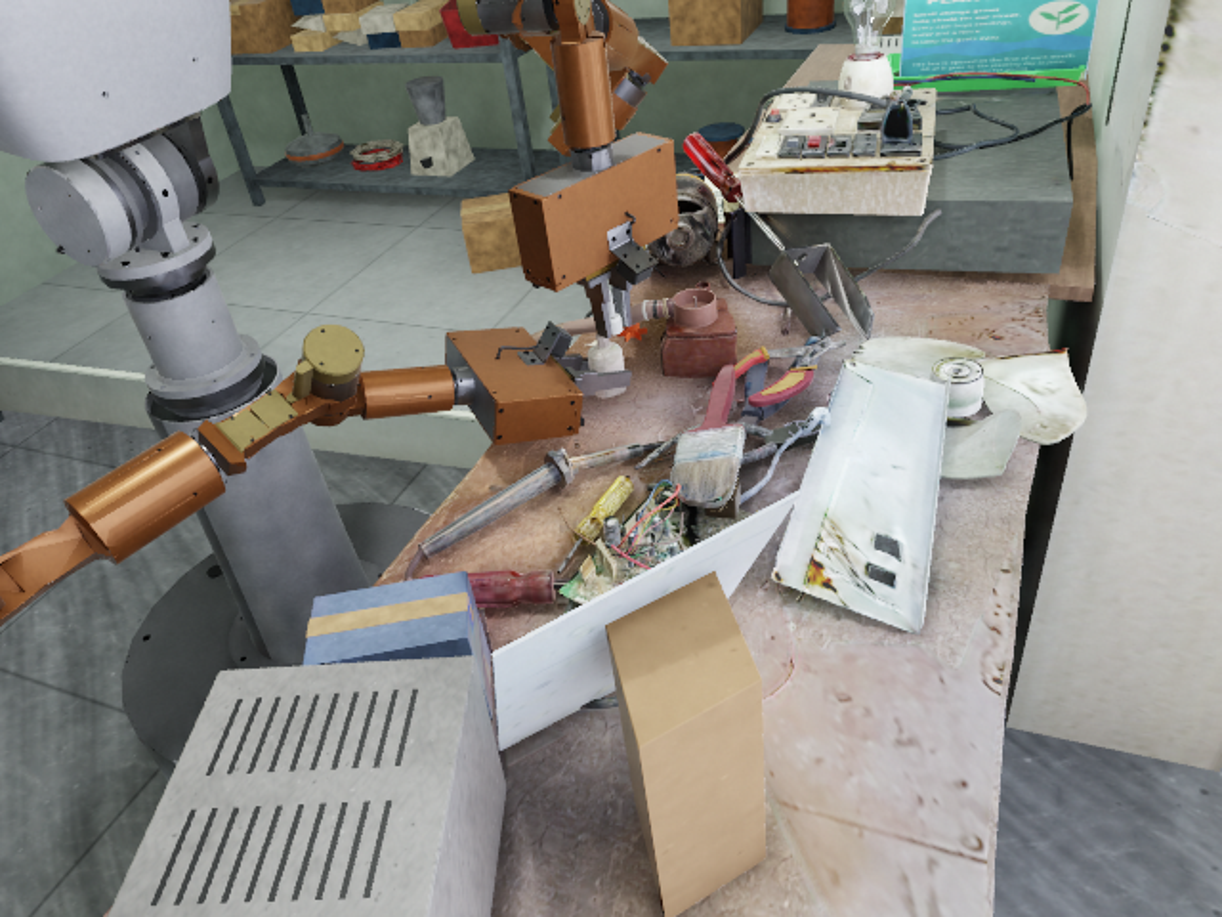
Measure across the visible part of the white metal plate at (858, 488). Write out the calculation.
Actual size ~ 10.7 cm
Edges: (800, 485), (937, 504)
Size in pixels = sqrt((937 - 800)**2 + (504 - 485)**2) = 138 px
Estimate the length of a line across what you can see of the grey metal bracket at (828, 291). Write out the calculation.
Actual size ~ 7.1 cm
Edges: (796, 315), (851, 275)
Size in pixels = sqrt((851 - 796)**2 + (315 - 275)**2) = 68 px
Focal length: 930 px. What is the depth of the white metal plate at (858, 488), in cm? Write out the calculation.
Distance from the camera = focal length * actual size / size in pixels = 930 * 10.7 / 138 = 72.1 cm
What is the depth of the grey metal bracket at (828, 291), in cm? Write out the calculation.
Distance from the camera = focal length * actual size / size in pixels = 930 * 7.1 / 68 = 97.1 cm
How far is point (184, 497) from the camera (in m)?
0.691
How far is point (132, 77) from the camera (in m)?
0.855
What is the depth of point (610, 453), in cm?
83.7
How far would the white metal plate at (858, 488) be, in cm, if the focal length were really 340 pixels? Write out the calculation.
Distance from the camera = focal length * actual size / size in pixels = 340 * 10.7 / 138 = 26.4 cm
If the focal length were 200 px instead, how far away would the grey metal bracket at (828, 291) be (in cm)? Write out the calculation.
Distance from the camera = focal length * actual size / size in pixels = 200 * 7.1 / 68 = 20.9 cm
